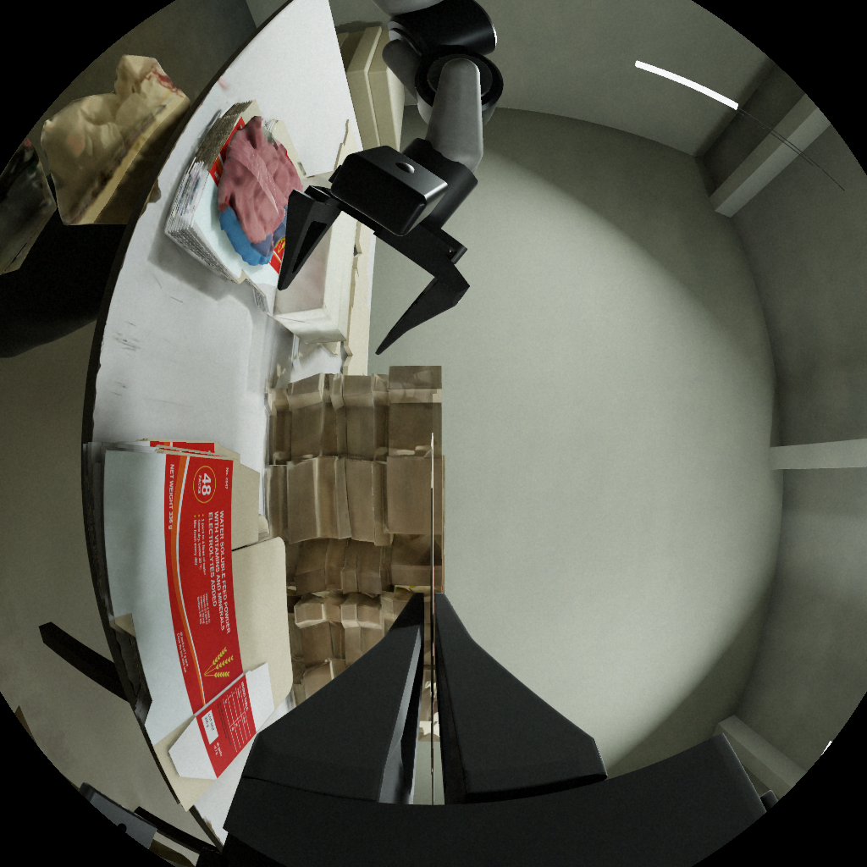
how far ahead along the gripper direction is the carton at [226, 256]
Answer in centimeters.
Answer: Approx. 22.4 cm
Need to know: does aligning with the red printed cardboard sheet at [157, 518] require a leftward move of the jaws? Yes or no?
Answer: Yes
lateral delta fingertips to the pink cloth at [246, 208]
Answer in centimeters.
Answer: Left 18.3 cm
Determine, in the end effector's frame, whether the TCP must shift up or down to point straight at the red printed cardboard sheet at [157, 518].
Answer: Down
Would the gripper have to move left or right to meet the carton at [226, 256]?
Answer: Left
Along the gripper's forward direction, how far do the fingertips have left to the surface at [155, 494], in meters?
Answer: Approx. 0.086 m
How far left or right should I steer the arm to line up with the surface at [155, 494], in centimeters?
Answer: Left 19.7 cm
